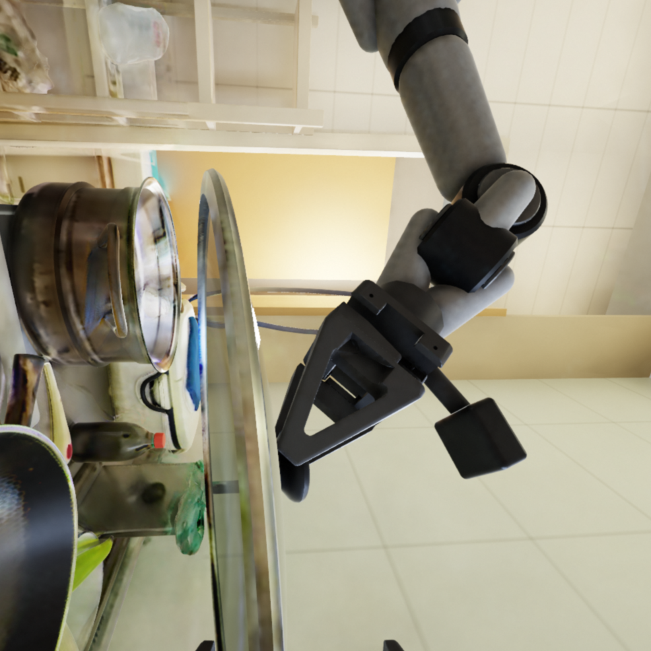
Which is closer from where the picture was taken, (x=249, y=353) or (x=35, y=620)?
(x=249, y=353)

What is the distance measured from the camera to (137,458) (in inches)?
34.89

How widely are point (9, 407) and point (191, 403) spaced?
0.413 meters

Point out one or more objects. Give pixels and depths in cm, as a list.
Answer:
- steel pot (76, 288): 46.4 cm
- glass pot lid (236, 559): 24.6 cm
- dark bottle (109, 437): 56.9 cm
- green pepper (94, 558): 45.2 cm
- dark brown handle (31, 372): 39.9 cm

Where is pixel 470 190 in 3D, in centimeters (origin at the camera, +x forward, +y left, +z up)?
(30.8, -10.6, 9.7)

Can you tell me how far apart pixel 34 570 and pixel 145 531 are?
0.184m

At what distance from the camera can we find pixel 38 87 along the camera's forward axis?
3.776 feet

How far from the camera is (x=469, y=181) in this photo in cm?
31.2

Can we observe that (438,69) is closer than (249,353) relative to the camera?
No

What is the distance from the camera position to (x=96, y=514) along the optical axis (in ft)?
1.782

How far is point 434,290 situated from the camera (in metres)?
0.284

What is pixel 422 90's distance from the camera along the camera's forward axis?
344mm

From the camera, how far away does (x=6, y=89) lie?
112.9 centimetres

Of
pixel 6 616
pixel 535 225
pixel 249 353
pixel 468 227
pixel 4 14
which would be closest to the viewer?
pixel 249 353

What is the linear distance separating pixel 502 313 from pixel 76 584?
59.19 inches

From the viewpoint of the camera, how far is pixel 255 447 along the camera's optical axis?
0.069 meters

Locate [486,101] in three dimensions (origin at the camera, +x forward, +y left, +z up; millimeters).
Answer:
(339, -126, 175)

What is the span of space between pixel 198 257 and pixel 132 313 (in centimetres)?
28.9
